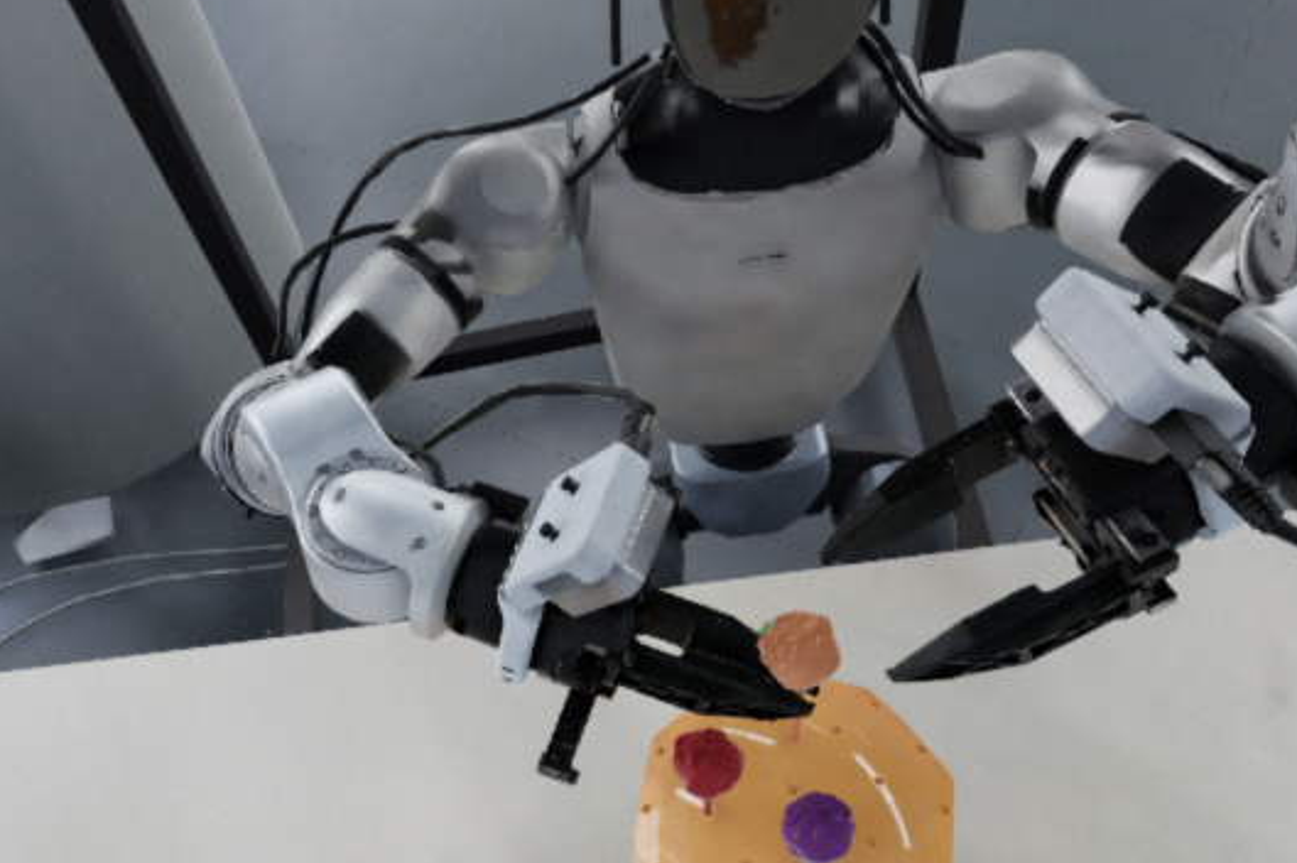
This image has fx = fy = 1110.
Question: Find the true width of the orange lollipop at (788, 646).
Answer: ~0.028 metres.

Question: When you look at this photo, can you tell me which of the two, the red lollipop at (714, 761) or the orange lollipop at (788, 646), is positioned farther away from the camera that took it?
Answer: The red lollipop.

